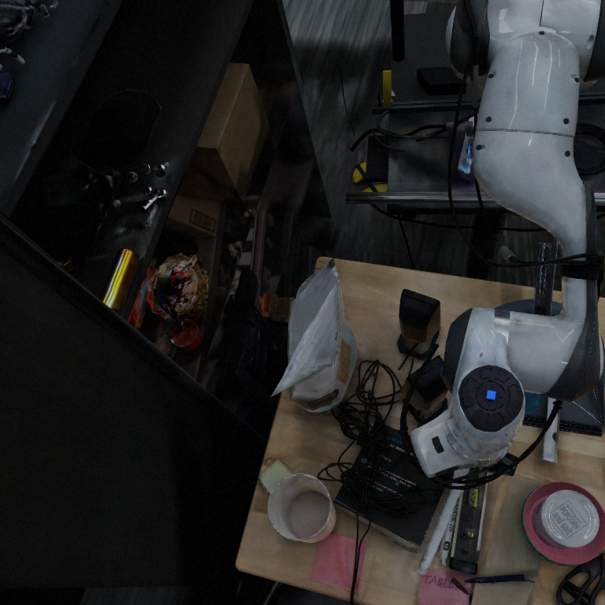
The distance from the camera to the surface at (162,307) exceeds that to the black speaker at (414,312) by 47cm.
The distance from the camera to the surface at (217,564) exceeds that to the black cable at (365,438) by 61cm.
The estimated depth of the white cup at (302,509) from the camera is 108cm.
